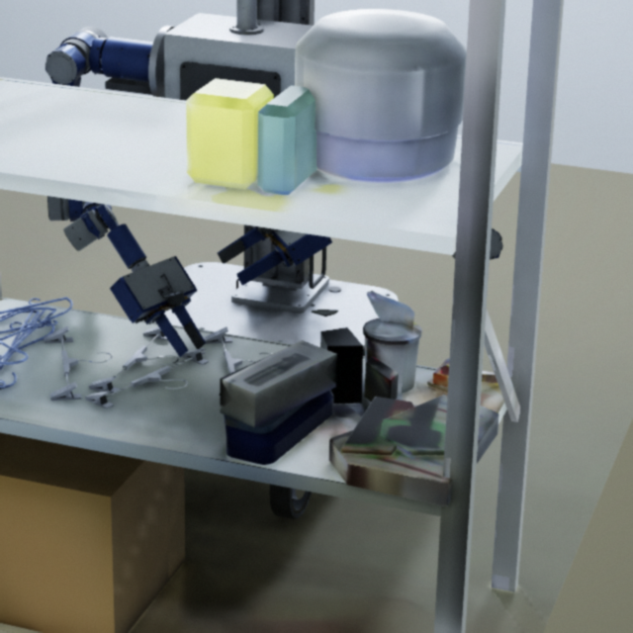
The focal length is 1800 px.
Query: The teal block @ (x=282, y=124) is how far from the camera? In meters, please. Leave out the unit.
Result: 2.92
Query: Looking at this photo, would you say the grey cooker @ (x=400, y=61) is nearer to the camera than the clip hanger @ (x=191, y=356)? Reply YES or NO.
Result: YES
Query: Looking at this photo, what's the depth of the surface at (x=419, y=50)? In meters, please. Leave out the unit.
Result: 2.96
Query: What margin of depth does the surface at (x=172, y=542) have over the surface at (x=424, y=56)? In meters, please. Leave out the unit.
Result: 0.62
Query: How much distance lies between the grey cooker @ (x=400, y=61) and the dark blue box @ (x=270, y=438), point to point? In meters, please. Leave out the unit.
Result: 0.68
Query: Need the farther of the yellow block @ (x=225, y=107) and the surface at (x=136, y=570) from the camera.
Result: surface at (x=136, y=570)
